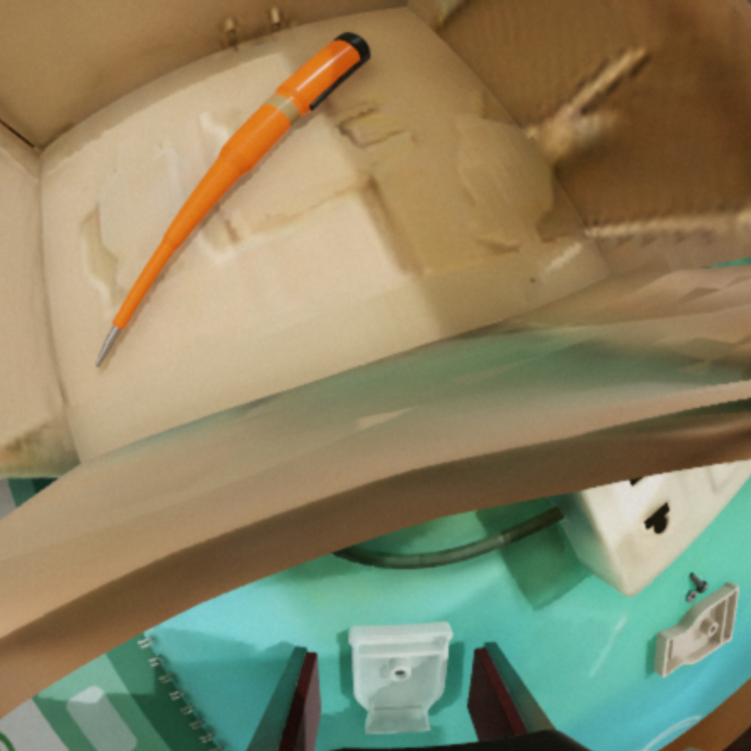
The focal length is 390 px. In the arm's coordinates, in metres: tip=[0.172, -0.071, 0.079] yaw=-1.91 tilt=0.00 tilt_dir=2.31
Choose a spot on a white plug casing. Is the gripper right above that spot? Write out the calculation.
White plug casing: pixel (398, 692)
Going straight down, the gripper lands at: (394, 672)
Gap right in the picture ≈ 0.002 m
Gap up in the picture ≈ -0.011 m
Picture right, in the arm's axes = (cos(yaw), sin(yaw)) = (cos(-1.91), sin(-1.91)) = (-0.333, -0.943)
Picture up, in the arm's axes = (-sin(yaw), cos(yaw)) = (0.943, -0.333)
Move = gap right × picture right + gap up × picture up = 0.002 × (-0.333, -0.943) + (-0.011) × (0.943, -0.333) = (-0.011, 0.002) m
Target = tip + move = (0.172, -0.071) + (-0.011, 0.002) = (0.161, -0.069) m
Length of the move = √((-0.011)² + 0.002²) = 0.011 m
Lined up (within 0.02 m)? 0.011 < 0.02, so yes
